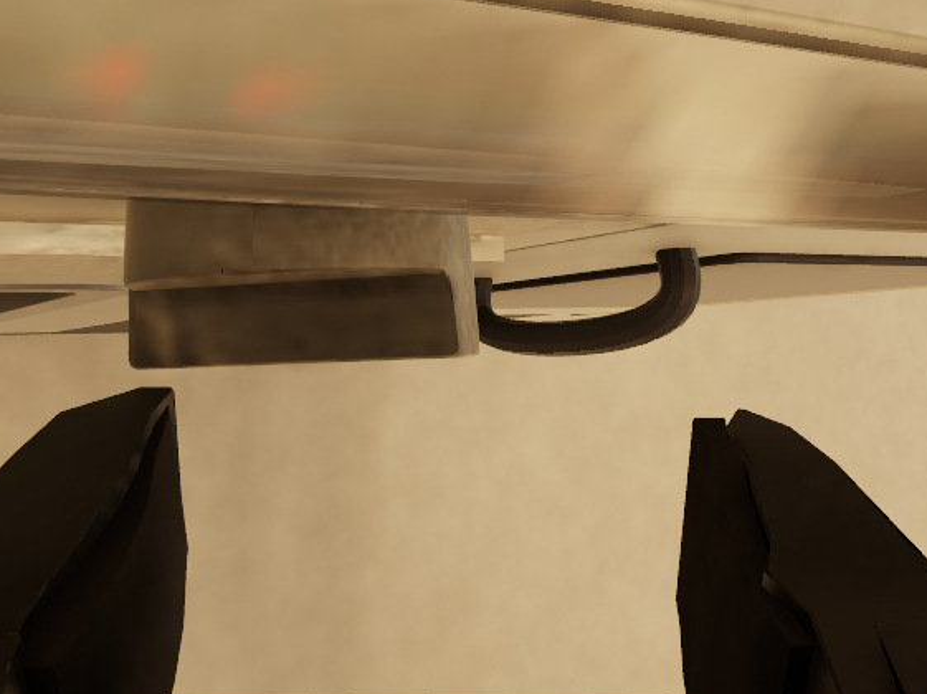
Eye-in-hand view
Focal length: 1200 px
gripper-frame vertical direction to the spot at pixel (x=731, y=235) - Down
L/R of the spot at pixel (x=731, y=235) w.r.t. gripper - Right
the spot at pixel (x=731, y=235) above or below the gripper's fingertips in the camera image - Above
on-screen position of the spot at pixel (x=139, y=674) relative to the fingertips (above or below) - Below
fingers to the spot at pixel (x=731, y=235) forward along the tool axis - 116 mm
